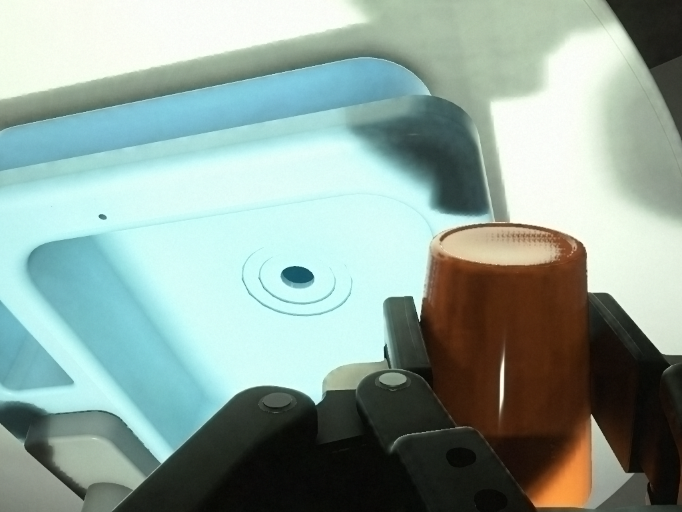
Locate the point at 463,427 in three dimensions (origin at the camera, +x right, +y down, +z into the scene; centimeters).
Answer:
(1.6, 2.3, 10.2)

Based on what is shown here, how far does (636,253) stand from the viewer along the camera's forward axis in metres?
0.413

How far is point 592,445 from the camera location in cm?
55.8

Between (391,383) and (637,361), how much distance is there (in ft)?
0.146

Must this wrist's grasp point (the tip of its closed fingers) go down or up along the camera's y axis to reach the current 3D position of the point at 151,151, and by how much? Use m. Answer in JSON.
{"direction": "up", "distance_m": 0.054}

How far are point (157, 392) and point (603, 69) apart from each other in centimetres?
26.8

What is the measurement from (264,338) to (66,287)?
0.122 metres

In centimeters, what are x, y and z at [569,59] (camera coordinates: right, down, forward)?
(9.8, -8.4, 33.0)

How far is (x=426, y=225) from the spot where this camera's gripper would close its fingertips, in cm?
18.5

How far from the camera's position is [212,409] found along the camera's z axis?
17.92 inches

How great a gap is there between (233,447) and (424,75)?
263 millimetres

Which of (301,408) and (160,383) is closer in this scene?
(301,408)

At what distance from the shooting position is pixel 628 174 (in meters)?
0.374

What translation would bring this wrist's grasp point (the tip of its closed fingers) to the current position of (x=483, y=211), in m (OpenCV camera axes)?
(0.016, -0.033, 0.097)

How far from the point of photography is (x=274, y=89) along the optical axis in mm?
326

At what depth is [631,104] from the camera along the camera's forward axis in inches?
13.56

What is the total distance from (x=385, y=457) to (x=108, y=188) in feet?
0.637

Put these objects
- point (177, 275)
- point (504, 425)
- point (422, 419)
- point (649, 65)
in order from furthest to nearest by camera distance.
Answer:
point (649, 65) > point (177, 275) > point (504, 425) > point (422, 419)

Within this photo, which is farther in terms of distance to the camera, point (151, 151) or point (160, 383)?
point (160, 383)

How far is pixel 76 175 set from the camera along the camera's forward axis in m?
0.275

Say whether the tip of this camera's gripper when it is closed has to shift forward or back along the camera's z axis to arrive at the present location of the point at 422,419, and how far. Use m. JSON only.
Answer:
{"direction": "back", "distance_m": 0.059}

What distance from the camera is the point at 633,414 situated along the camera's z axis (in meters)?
0.135

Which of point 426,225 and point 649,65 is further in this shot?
point 649,65

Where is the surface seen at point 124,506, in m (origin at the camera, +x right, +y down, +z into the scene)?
(-0.027, 0.031, 0.095)

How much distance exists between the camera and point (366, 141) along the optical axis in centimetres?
24.8

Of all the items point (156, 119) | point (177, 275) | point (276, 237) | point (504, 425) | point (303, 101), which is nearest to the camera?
point (504, 425)

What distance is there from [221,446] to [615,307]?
88mm
